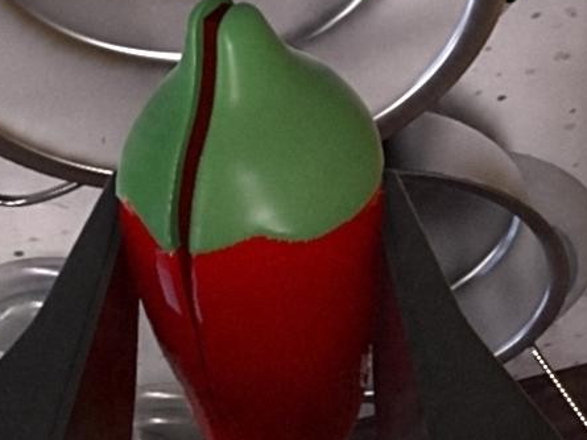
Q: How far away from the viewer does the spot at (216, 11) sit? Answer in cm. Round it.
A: 11
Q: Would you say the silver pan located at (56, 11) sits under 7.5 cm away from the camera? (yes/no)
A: no
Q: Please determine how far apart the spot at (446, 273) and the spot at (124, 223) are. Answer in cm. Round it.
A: 18
